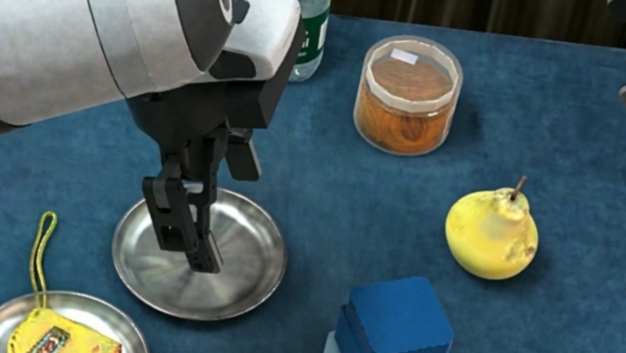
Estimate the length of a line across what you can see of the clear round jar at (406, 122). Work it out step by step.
Physical size ≈ 8.3 cm
Opposite edges: (354, 108), (447, 133)
Apparent size = √((447 - 354)² + (133 - 108)²) = 96 px
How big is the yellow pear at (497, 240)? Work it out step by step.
Physical size ≈ 7.1 cm
Opposite edges: (480, 191), (510, 276)
Apparent size = √((510 - 480)² + (276 - 191)²) = 90 px
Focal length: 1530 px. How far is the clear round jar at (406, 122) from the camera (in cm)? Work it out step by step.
Depth = focal length · physical size / apparent size = 1530 · 8.3 / 96 = 132.3 cm
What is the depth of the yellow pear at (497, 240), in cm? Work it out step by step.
Depth = focal length · physical size / apparent size = 1530 · 7.1 / 90 = 120.7 cm
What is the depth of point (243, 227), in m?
1.247
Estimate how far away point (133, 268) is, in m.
1.207
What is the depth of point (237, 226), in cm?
124.7
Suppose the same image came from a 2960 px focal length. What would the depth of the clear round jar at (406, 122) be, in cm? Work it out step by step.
Depth = focal length · physical size / apparent size = 2960 · 8.3 / 96 = 255.9 cm
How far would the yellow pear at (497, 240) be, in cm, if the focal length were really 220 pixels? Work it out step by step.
Depth = focal length · physical size / apparent size = 220 · 7.1 / 90 = 17.4 cm
